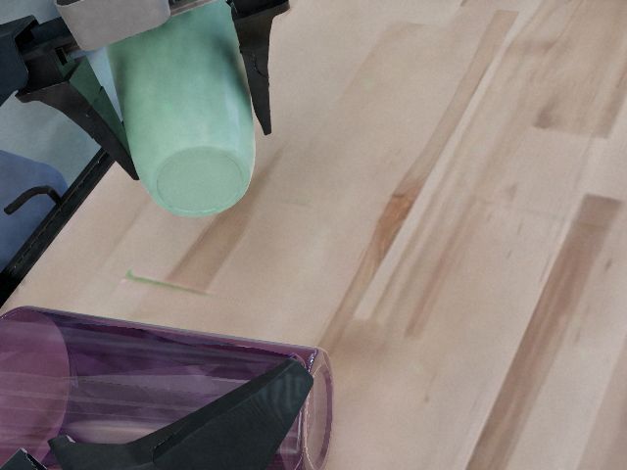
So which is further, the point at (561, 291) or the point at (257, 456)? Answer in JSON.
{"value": "point at (561, 291)"}
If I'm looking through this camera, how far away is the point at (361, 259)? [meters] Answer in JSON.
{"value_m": 0.43}
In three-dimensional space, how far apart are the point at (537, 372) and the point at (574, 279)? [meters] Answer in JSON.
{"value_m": 0.05}
